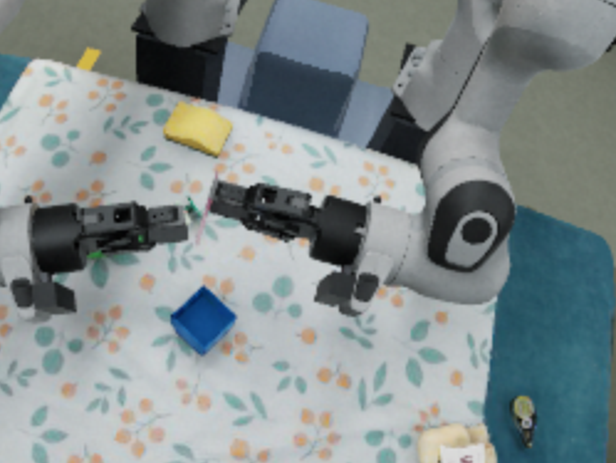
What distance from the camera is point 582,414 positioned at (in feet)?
2.72

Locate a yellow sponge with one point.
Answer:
(206, 139)

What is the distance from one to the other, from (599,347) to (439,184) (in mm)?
547

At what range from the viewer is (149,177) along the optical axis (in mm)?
852

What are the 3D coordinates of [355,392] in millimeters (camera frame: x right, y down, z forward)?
(64, 221, 769)

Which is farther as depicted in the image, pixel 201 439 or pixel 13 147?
pixel 13 147

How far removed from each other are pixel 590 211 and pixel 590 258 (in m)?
1.21

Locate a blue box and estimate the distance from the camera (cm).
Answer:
(199, 323), 74.5 cm

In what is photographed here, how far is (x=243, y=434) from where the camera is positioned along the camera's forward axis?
710mm

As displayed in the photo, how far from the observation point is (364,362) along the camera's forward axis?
79.2cm

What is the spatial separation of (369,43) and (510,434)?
1730 mm

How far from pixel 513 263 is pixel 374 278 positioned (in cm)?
42.8

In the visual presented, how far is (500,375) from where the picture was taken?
83.1 centimetres

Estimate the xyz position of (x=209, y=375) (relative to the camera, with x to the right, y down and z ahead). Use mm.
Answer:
(-132, 188, 736)

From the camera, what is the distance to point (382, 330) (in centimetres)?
82.1

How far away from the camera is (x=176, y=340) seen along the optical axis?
0.75m

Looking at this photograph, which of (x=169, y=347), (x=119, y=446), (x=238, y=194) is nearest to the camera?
(x=238, y=194)

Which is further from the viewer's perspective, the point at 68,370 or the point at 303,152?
the point at 303,152

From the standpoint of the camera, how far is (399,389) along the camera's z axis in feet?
2.57
